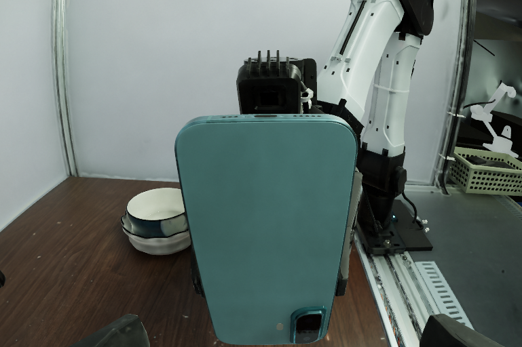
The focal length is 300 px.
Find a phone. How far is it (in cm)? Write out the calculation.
Location: (250, 253)
Edge pixels: (188, 229), (346, 229)
Span in the image = 346 - 188 = 158 px
Actual span ≈ 7.0 cm
Depth = focal length * actual span / span in the image = 300 * 7.0 / 158 = 13.3 cm
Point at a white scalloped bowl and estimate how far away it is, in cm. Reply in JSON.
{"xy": [153, 248], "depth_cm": 42.6}
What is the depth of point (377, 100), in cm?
44.4
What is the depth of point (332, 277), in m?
0.148
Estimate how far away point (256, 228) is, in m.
0.130
